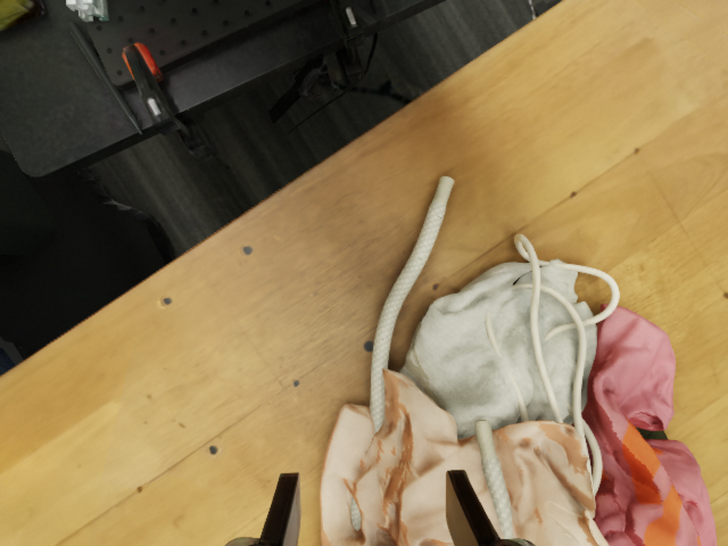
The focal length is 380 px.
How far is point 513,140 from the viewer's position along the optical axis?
1.069 feet

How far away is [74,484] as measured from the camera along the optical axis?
0.318m

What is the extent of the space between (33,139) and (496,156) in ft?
1.612

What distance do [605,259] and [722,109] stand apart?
168 mm

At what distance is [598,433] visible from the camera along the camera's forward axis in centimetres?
26.5

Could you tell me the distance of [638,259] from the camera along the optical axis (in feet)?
1.090

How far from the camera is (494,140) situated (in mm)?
325

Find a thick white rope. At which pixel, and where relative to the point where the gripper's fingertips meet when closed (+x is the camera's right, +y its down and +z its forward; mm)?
(439, 201), offset (58, -145, 161)

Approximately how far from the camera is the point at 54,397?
31.6cm

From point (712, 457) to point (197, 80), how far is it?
63.8 cm

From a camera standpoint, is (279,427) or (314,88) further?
(314,88)

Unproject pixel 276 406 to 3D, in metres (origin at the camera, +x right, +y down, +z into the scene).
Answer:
(-0.074, 0.114, 0.323)

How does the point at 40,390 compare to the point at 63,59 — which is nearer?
the point at 40,390

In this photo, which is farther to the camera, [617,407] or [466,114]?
[466,114]

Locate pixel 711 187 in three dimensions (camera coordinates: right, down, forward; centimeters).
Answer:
(30.7, -7.6, 33.3)

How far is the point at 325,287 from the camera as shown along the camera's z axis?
322 millimetres

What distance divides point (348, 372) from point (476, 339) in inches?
4.33

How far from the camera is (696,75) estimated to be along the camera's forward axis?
33.1 centimetres

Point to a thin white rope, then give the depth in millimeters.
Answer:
[577,421], 264 millimeters
